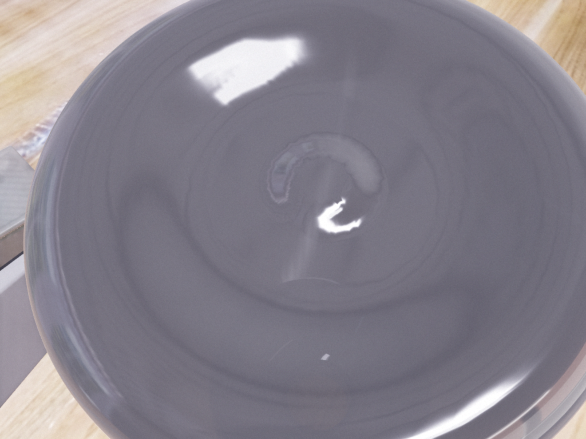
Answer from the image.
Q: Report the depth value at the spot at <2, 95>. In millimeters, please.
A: It's about 435 mm away.
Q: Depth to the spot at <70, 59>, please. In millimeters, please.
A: 463 mm, roughly.
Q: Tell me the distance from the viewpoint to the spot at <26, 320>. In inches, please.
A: The spot at <26, 320> sits about 2.5 in away.
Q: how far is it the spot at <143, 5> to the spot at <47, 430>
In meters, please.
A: Looks like 0.375 m.
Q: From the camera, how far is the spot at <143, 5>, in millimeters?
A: I'd estimate 510 mm.
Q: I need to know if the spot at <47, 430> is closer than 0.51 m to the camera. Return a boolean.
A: true
